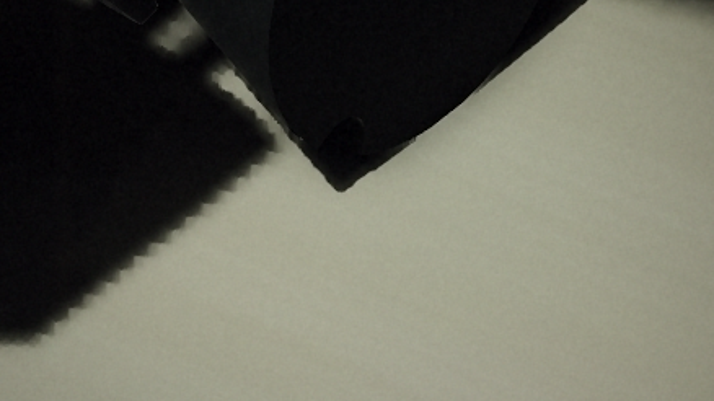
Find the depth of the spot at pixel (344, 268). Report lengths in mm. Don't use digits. Six hundred thirty-three millimetres.
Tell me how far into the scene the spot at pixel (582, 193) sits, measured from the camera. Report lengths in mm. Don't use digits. Six hundred forty-one millimetres.
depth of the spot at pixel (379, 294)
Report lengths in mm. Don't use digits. Six hundred thirty millimetres.
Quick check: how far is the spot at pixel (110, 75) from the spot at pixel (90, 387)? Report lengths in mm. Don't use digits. Fifty-eight millimetres.
